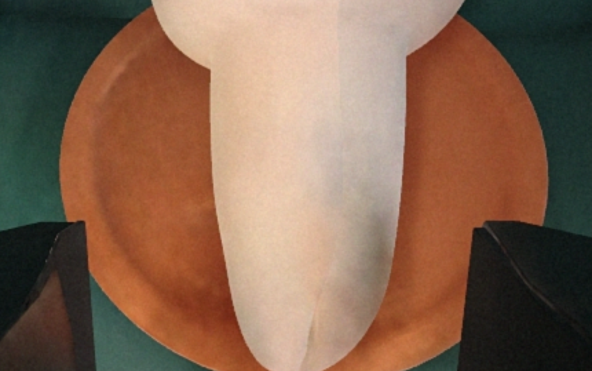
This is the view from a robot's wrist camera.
Prompt: Please report the distance between the lens and the spot at pixel (514, 53). I need it in mm.
Response: 144 mm

Prompt: Please report the distance between the lens and the spot at pixel (252, 43). I need it in mm.
Response: 84 mm

Prompt: Please report the distance between the lens and the spot at pixel (470, 8). I need it in mm.
Response: 140 mm

